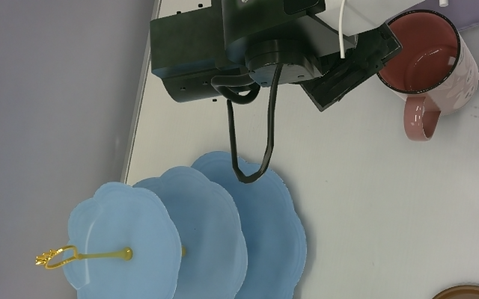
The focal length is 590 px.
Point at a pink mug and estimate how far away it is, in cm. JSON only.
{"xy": [430, 61], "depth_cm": 69.6}
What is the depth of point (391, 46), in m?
0.471
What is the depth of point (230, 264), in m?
0.685
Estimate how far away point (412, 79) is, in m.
0.705
